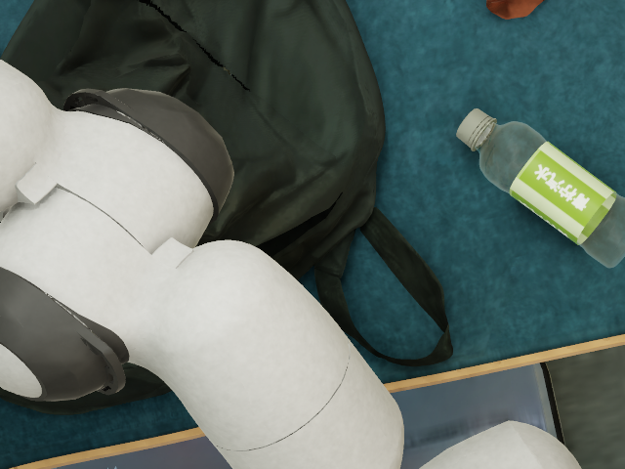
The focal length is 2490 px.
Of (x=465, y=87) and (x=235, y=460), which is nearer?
(x=235, y=460)

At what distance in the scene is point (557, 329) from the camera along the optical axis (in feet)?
6.75

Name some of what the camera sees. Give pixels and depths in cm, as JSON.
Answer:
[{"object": "clear plastic bottle", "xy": [513, 145], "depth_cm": 203.4}]

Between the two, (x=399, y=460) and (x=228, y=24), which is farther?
(x=228, y=24)

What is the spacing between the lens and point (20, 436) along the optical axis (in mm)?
2118

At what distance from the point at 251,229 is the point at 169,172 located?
0.45 meters

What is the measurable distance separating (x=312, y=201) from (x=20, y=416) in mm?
322

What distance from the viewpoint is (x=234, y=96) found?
2.08 meters

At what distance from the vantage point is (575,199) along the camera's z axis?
6.624 feet

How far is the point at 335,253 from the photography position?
2.09 m

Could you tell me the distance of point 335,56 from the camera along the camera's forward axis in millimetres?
2084

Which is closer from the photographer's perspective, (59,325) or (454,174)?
(59,325)

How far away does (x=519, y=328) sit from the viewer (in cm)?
206.3

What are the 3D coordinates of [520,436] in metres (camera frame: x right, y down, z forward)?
(0.140, 0.135, 1.668)

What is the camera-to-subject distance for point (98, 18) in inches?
82.68

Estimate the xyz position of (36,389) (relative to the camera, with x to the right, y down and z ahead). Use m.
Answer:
(-0.171, 0.096, 1.540)

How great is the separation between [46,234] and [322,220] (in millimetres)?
547

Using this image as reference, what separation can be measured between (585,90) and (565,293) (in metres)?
0.17
